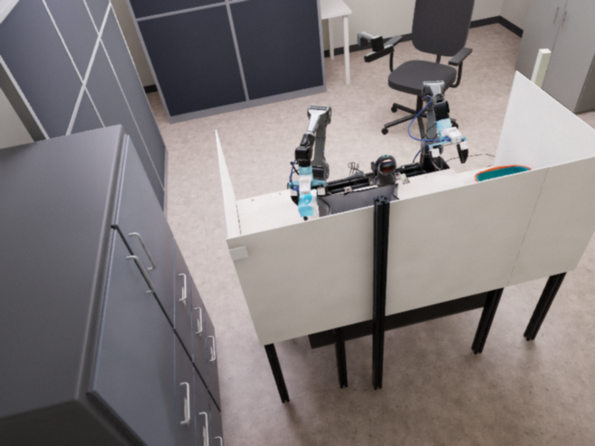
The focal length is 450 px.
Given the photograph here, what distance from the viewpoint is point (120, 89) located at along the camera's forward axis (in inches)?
114.35

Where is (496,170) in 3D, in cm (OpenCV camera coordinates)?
(94.1, -24.8, 211.3)

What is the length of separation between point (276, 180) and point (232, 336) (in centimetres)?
142.8

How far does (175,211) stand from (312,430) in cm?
197.9

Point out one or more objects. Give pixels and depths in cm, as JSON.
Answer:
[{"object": "white post", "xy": [542, 58], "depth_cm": 225.7}, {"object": "round black gadget", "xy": [388, 165], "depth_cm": 211.9}]

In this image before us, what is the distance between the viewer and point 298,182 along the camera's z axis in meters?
1.972

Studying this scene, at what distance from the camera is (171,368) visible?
5.030 feet

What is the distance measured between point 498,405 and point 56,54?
8.566 ft

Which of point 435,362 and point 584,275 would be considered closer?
point 435,362

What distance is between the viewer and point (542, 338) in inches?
93.68

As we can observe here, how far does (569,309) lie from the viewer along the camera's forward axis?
2.486 m

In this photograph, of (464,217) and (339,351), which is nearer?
(464,217)

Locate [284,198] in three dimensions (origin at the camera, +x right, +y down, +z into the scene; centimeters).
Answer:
(-6.3, -12.1, 220.5)

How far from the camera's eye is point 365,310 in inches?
72.66

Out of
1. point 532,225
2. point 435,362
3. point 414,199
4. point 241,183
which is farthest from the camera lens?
point 241,183

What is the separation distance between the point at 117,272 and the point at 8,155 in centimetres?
75.8

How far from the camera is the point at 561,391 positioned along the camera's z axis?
2.175 m

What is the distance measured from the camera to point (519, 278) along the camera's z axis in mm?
1914
